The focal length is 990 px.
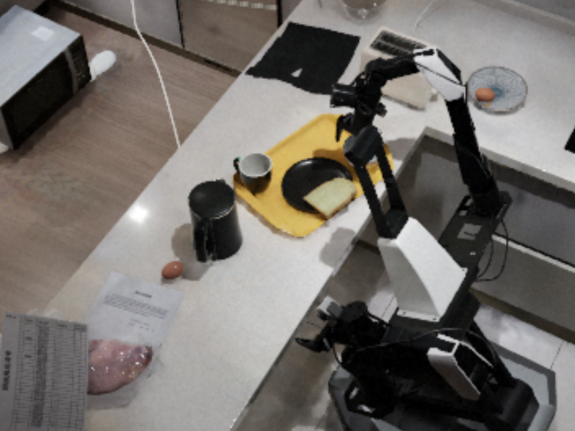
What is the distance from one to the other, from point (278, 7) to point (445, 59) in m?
1.443

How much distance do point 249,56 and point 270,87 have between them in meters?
1.117

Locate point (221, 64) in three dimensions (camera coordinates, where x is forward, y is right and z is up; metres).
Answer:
(4.242, -0.281, 0.643)

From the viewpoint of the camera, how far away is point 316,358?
11.193ft

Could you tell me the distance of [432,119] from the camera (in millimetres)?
2939

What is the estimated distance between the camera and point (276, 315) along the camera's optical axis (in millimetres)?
2535

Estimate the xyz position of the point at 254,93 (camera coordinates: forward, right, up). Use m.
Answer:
(3.021, -0.101, 0.370)

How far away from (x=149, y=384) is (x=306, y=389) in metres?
1.014

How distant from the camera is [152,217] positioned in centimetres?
273.8

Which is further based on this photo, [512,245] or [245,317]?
[512,245]

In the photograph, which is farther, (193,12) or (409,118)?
(193,12)

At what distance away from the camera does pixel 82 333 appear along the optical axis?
8.009 ft

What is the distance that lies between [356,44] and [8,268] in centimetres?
154.4

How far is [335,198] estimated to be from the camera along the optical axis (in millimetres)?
2707

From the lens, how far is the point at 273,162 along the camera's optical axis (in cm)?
284.6

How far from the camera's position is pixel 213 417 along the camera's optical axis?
2.366 metres

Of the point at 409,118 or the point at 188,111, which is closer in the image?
the point at 409,118
